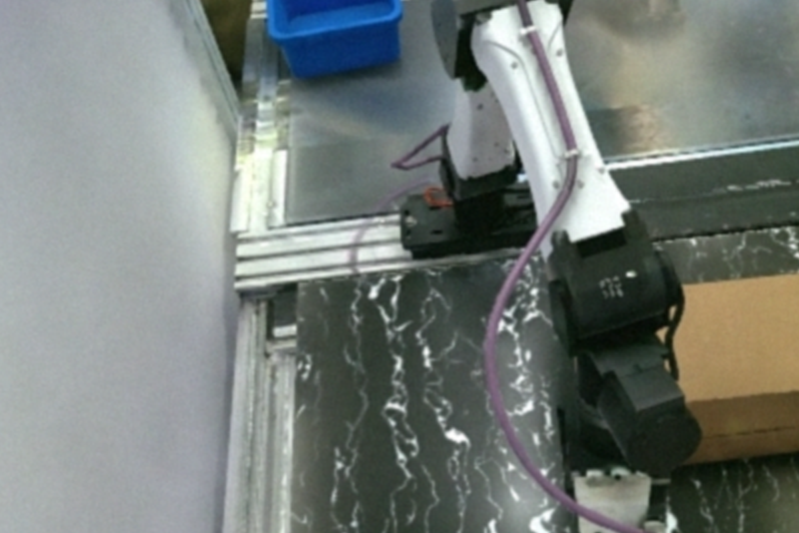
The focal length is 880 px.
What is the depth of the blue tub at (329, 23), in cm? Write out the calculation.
True span ≈ 18.9 cm
Opposite edges: (268, 25), (402, 2)
Span in the image = sqrt((402 - 268)^2 + (25 - 2)^2) = 136 px
Distance = focal length * true span / span in the image = 880 * 18.9 / 136 = 122.3 cm
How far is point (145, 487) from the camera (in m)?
0.82
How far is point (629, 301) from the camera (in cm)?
61.4
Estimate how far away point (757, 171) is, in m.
1.11
